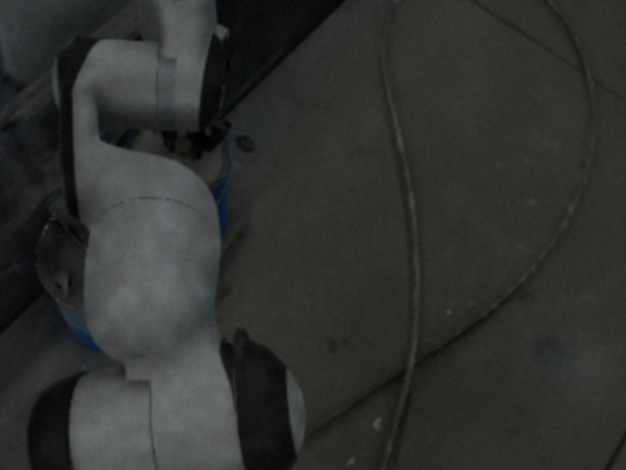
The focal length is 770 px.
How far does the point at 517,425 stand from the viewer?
1.264m

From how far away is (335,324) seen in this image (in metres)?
1.298

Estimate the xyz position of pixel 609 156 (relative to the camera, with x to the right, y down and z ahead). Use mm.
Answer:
(580, -153, 1512)

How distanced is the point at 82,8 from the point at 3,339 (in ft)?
1.931

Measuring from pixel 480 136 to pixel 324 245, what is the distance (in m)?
0.394

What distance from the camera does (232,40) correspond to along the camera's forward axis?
1276mm

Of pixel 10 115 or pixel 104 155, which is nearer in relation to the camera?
pixel 104 155

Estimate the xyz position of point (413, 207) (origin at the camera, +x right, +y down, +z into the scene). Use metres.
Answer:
(0.183, -0.050, 1.399)

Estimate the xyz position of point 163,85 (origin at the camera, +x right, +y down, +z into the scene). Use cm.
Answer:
(-15.6, -15.5, 80.0)

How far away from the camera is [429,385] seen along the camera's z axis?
50.13 inches

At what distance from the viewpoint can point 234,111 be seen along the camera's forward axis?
1.451 m

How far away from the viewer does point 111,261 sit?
0.579 meters

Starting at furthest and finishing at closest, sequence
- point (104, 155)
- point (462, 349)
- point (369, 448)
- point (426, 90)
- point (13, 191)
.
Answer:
point (426, 90) → point (462, 349) → point (369, 448) → point (13, 191) → point (104, 155)

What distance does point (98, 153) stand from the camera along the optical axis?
0.682 m

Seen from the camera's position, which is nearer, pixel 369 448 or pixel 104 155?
pixel 104 155

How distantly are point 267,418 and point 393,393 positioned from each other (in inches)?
28.37

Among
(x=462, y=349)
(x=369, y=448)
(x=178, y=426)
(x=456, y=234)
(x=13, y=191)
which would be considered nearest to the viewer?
(x=178, y=426)

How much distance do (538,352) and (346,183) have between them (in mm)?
449

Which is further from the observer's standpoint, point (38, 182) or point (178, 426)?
point (38, 182)

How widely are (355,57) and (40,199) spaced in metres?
0.725

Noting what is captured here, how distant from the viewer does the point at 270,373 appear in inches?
23.12

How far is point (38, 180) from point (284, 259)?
45.3cm

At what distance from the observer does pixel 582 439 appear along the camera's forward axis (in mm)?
1267
